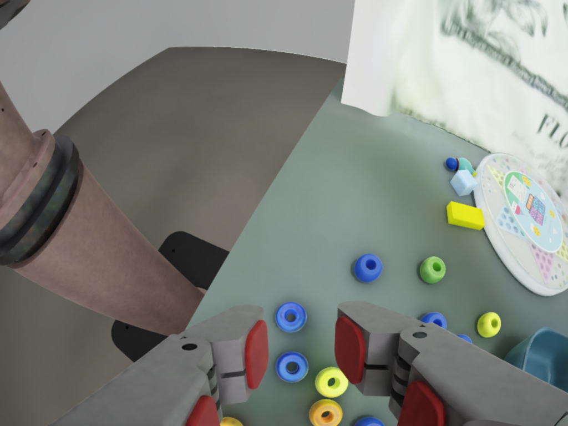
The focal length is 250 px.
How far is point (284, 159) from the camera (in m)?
1.37
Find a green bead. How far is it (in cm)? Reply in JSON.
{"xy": [431, 267], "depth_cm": 22.5}
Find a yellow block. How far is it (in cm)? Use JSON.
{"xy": [469, 217], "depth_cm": 26.6}
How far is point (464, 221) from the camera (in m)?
0.26
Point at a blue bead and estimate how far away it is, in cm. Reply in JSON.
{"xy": [297, 308], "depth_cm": 20.9}
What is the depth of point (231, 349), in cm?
8.8
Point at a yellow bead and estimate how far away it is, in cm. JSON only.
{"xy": [490, 326], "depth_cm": 18.1}
